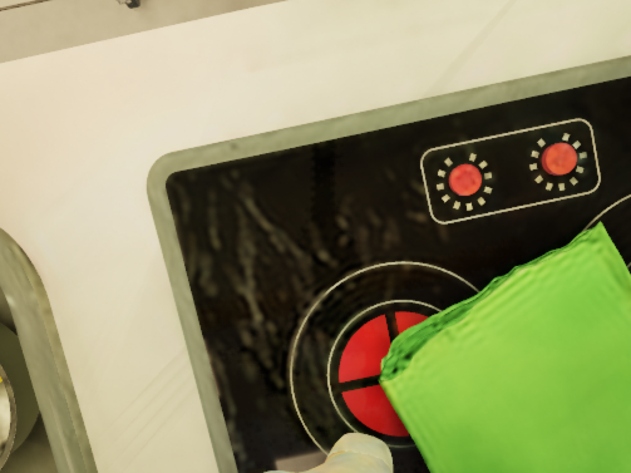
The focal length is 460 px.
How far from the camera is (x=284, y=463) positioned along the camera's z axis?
0.186m

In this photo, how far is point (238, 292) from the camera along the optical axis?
0.593 feet

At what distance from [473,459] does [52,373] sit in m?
0.169

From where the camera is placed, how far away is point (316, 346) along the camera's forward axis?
182 millimetres

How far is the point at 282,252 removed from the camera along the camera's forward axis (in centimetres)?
17.9

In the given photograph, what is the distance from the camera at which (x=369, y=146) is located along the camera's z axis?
0.576 feet

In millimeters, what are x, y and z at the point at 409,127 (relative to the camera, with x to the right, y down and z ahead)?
(36, -42, 175)

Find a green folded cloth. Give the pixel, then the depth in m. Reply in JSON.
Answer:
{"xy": [542, 461], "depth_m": 0.175}

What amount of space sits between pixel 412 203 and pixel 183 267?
9.2 centimetres

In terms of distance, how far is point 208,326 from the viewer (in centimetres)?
18.2

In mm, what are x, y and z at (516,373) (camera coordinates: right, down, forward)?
(78, 53, 173)

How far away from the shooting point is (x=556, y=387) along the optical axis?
17.3 cm

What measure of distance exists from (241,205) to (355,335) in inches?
2.68

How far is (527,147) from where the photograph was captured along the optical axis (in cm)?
17.4
